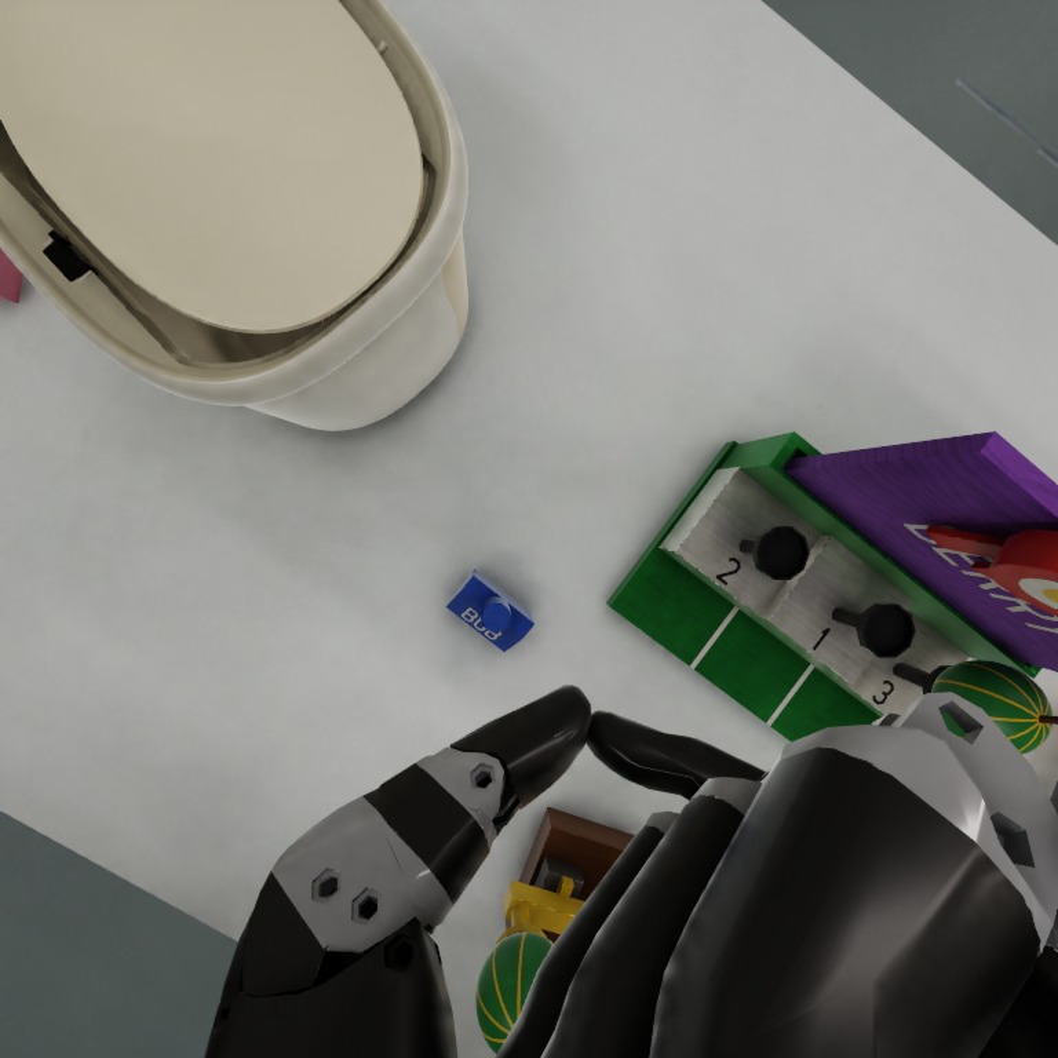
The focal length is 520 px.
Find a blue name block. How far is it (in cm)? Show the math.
Pixel: (481, 604)
Edges: (460, 587), (523, 637)
Size in the image = sqrt((523 - 460)^2 + (637 - 587)^2) = 80 px
Actual size: about 4.1 cm
Distance = focal length * actual size / size in the image = 520 * 4.1 / 80 = 26.6 cm
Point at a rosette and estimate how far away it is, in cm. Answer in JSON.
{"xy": [1033, 553], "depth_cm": 14.4}
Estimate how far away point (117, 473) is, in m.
0.268
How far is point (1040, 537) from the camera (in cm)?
14.4
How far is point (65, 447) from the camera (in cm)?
26.5
